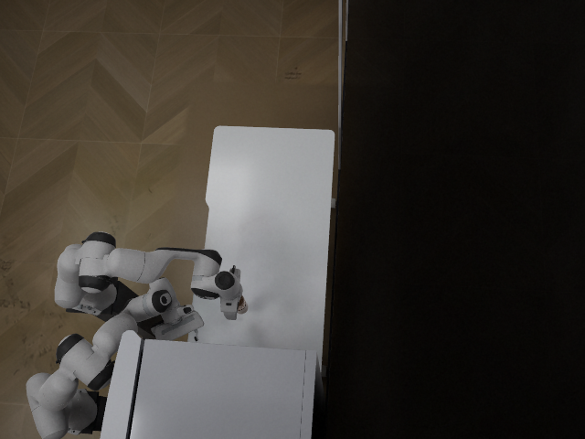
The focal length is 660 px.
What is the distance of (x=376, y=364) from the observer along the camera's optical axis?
11.669ft

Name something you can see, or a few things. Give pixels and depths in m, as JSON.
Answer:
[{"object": "fridge", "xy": [128, 357], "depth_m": 1.927}]

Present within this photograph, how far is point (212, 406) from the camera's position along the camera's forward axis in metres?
1.86

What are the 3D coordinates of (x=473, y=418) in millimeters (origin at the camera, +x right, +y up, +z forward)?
(941, -1036, 3433)

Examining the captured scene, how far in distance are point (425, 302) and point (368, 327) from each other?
347 millimetres

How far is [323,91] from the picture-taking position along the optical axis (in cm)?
413.7

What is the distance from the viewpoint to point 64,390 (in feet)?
7.26

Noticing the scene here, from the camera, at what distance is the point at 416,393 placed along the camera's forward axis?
3.49m

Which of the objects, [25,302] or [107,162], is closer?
[25,302]

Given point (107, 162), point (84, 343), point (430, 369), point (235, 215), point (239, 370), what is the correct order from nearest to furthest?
point (239, 370) < point (84, 343) < point (235, 215) < point (430, 369) < point (107, 162)

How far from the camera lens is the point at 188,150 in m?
4.06

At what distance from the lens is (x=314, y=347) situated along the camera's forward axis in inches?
113.47

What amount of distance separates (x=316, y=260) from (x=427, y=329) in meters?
0.95

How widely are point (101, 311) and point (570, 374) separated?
2.41m

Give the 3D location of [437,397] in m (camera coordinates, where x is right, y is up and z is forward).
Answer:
(0.765, -0.939, 3.479)

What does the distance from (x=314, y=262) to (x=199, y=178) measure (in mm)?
1265

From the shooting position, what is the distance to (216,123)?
4.11 m

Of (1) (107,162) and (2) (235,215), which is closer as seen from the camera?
(2) (235,215)
